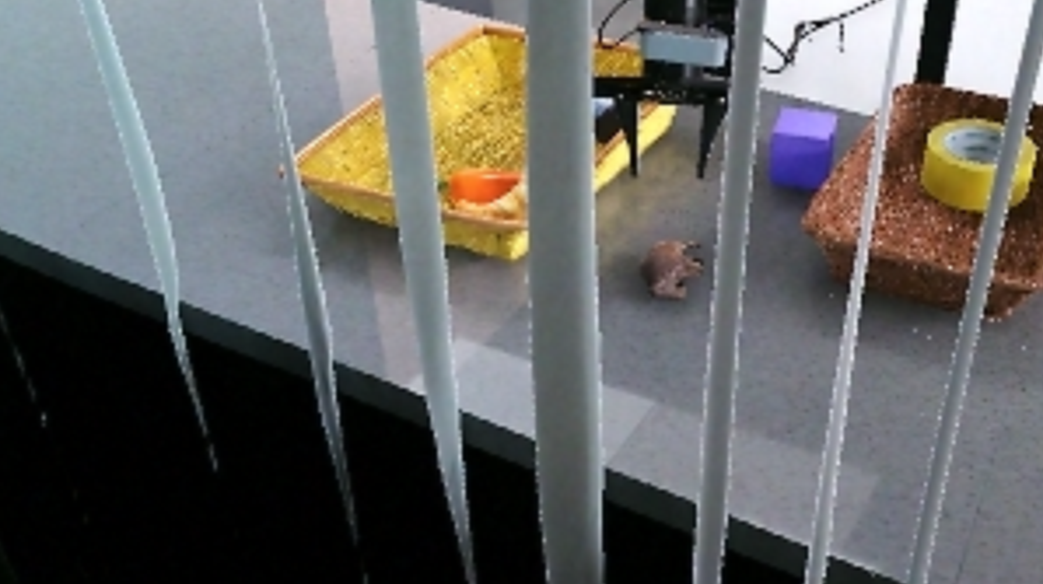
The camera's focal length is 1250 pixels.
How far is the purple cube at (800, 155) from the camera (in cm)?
133.2
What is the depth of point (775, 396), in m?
1.057
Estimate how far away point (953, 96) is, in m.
1.341
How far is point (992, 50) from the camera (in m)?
1.767
